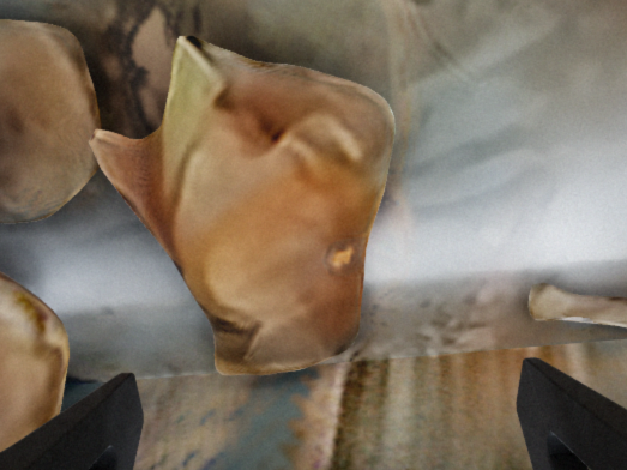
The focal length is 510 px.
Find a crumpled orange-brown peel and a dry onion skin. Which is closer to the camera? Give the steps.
Crumpled orange-brown peel: pixel (251, 253), depth ≈ 16.1 cm
Dry onion skin: pixel (566, 303), depth ≈ 18.6 cm
Comparison: 16.1 < 18.6
Answer: crumpled orange-brown peel
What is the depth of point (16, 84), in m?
0.149
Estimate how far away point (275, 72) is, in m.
0.133
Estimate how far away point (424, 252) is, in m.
0.184
